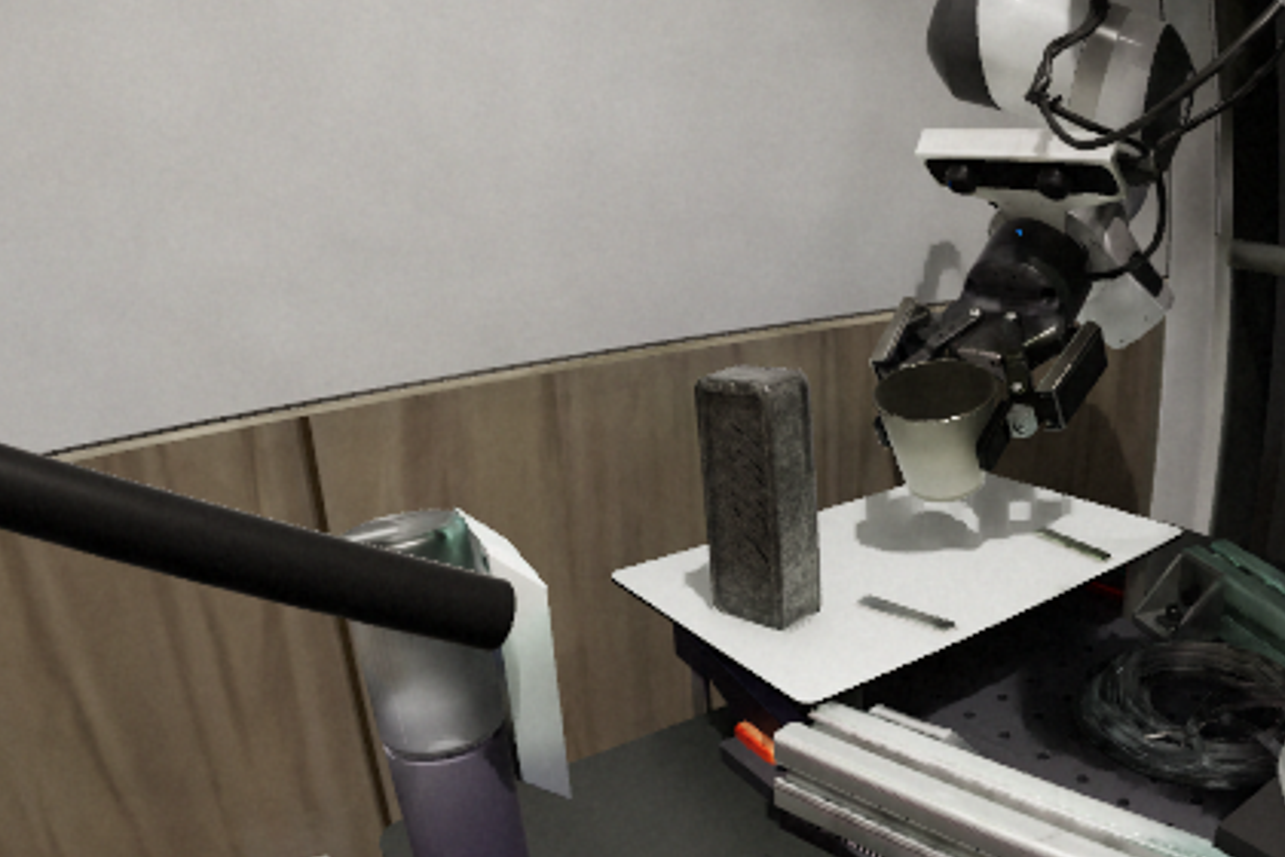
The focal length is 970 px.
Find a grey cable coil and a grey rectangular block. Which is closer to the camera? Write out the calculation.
Grey cable coil: at (1161, 760), depth: about 38.1 cm
Grey rectangular block: at (738, 448), depth: about 46.7 cm
Depths: 38.1 < 46.7
Answer: grey cable coil
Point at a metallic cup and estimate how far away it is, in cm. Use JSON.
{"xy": [937, 393], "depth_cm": 54.9}
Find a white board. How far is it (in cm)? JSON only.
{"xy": [882, 558], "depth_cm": 55.1}
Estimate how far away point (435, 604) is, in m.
0.180
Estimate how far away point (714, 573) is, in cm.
50.2
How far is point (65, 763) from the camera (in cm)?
66.3
